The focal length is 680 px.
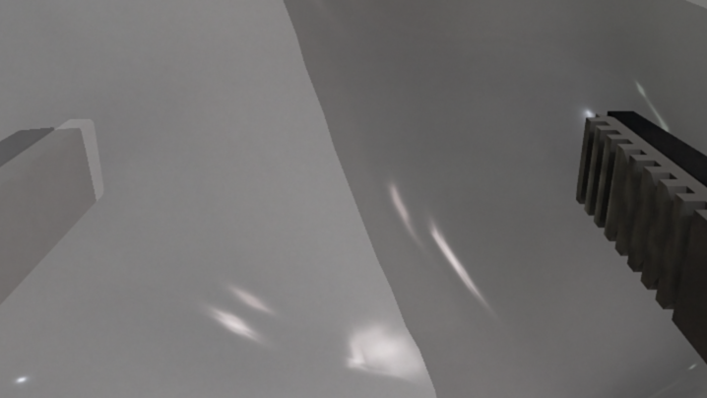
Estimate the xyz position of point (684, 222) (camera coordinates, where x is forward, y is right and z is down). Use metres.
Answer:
(0.066, 0.032, 0.002)

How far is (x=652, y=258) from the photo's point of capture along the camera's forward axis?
7.2 centimetres

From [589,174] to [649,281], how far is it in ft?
0.073

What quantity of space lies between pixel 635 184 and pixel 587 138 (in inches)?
0.66

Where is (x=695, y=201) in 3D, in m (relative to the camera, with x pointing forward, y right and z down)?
(0.065, 0.033, 0.000)

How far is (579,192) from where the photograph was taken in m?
0.096

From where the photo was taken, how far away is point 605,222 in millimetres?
88

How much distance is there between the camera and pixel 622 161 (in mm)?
81

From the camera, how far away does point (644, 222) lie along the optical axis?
0.075m

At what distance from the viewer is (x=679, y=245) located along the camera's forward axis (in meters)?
0.067

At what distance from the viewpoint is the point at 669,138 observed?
0.274ft

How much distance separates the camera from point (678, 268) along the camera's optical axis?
0.068 meters

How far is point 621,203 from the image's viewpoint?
0.082 metres

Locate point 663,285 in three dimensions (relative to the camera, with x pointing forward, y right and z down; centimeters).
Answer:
(7.0, 3.2, 0.9)
